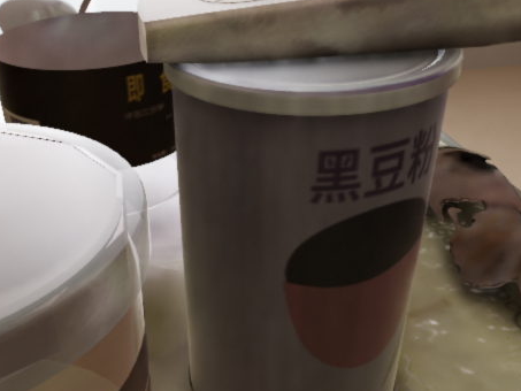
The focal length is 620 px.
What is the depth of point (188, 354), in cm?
32.9
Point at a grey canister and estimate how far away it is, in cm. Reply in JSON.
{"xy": [331, 262], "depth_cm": 21.6}
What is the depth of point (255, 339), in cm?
24.2
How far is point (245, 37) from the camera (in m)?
0.202
